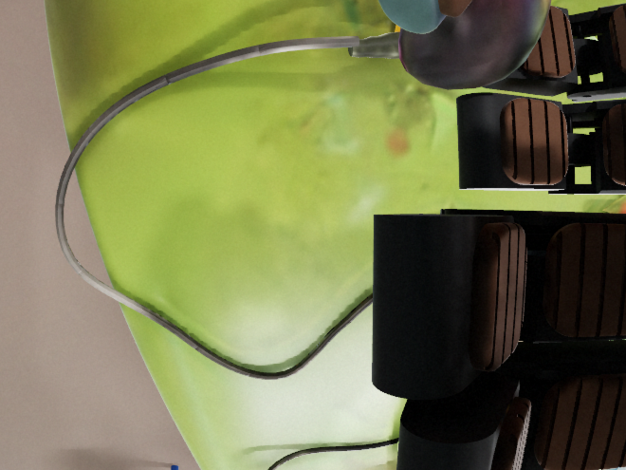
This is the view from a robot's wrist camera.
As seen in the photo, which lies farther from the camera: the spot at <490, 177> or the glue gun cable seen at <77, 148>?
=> The glue gun cable seen at <77, 148>
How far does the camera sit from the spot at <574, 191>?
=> 86 millimeters
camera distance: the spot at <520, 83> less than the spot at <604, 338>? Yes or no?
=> No
